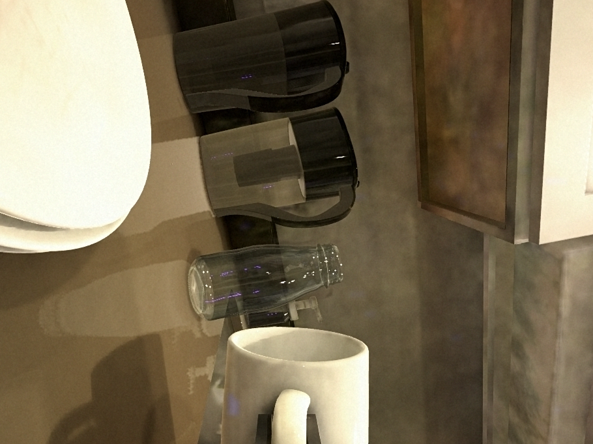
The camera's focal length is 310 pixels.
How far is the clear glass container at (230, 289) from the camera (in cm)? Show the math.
Physical span: about 16.4 cm
Edge pixels: (189, 291), (341, 261)
Apparent span = sqrt((341 - 189)^2 + (291 - 261)^2) = 155 px
Distance = focal length * physical span / apparent span = 310 * 16.4 / 155 = 32.8 cm
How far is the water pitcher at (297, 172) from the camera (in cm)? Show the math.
Physical span: about 24.5 cm
Edge pixels: (206, 192), (351, 161)
Apparent span = sqrt((351 - 206)^2 + (192 - 161)^2) = 148 px
Distance = focal length * physical span / apparent span = 310 * 24.5 / 148 = 51.3 cm
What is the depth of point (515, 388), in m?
0.660
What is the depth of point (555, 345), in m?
0.518
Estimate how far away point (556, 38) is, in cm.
35.0
